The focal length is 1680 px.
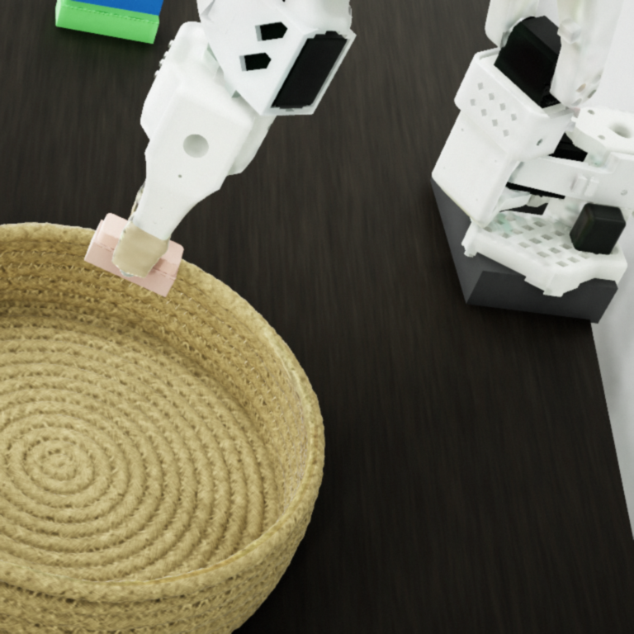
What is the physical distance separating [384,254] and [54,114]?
0.19m

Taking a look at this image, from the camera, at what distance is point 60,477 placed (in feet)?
2.31

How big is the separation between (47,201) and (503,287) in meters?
0.24

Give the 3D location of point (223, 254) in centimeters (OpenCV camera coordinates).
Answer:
(-4.7, -3.1, 84.6)

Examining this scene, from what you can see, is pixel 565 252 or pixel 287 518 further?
pixel 565 252

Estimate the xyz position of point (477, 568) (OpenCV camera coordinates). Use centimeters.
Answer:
(7.1, 11.2, 74.6)

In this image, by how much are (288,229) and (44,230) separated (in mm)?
171

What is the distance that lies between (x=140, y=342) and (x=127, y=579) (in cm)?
13.8

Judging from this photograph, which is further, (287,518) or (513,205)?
(513,205)

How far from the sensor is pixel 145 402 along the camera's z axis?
74.9 cm

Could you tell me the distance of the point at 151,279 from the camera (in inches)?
27.69

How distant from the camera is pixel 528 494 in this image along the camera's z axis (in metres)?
0.79

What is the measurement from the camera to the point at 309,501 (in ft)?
2.20

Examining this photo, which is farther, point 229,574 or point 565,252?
point 565,252

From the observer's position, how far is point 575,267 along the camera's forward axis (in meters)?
0.87

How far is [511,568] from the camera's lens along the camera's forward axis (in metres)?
0.75

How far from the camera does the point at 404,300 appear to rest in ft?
2.83
